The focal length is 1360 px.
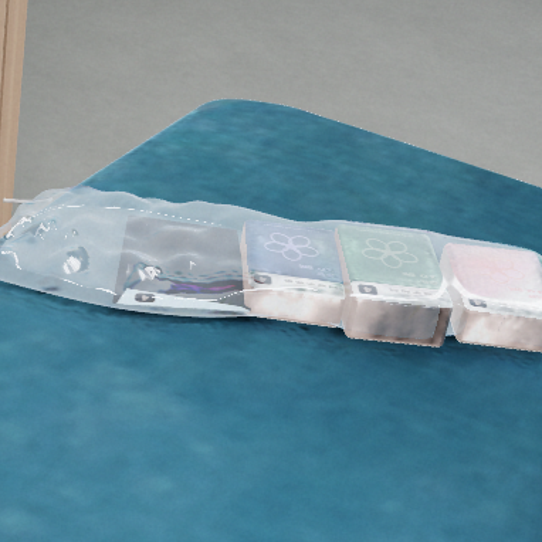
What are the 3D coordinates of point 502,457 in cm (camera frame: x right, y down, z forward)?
(11.0, 8.8, 64.4)

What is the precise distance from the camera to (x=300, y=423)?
0.640 metres

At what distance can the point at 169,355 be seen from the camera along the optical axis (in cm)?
67.1

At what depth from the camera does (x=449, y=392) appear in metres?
0.685

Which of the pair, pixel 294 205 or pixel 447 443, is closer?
pixel 447 443

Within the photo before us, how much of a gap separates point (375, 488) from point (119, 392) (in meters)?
0.128

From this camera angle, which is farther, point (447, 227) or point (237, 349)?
point (447, 227)

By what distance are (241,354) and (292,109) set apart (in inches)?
12.80

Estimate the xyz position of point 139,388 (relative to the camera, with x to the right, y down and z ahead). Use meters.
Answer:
(-0.063, 0.056, 0.643)

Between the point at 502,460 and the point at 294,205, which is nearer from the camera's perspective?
the point at 502,460

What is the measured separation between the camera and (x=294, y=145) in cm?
91.4

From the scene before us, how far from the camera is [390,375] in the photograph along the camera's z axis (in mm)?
689

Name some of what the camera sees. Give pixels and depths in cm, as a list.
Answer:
- green tissue packet (443,327): 71.3 cm
- pink tissue packet (484,328): 72.4 cm

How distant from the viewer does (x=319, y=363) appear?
687 millimetres

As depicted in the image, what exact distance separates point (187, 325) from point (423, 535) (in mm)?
179

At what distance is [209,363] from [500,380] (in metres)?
0.152

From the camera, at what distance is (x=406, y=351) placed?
71.2cm

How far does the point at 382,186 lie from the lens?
0.881 m
